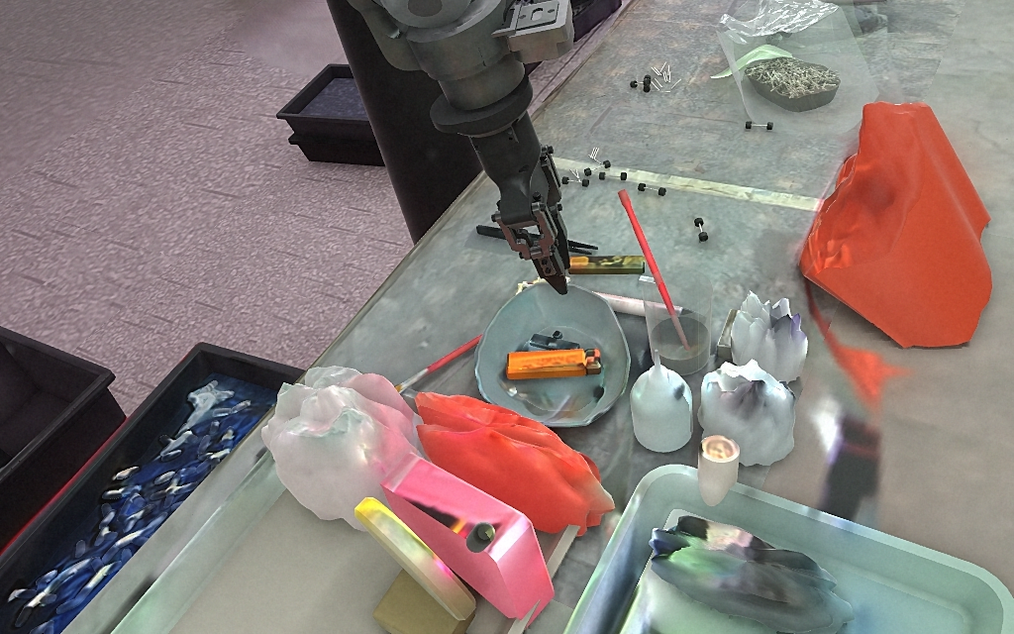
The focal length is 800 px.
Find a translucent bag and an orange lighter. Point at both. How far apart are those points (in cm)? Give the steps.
Translucent bag: pixel (357, 414), depth ≈ 56.5 cm
Orange lighter: pixel (581, 363), depth ≈ 68.9 cm
Gap across the image ≈ 17.3 cm
Depth gap = 68.9 − 56.5 = 12.4 cm
Total distance = √(gap across the image² + depth gap²) = √(17.3² + 12.4²) = 21.3 cm
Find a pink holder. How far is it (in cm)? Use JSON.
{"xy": [502, 568], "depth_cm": 48.3}
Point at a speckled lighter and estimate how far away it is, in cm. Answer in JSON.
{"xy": [622, 262], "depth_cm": 77.4}
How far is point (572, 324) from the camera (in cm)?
73.8
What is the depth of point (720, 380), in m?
0.592
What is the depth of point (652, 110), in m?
0.965
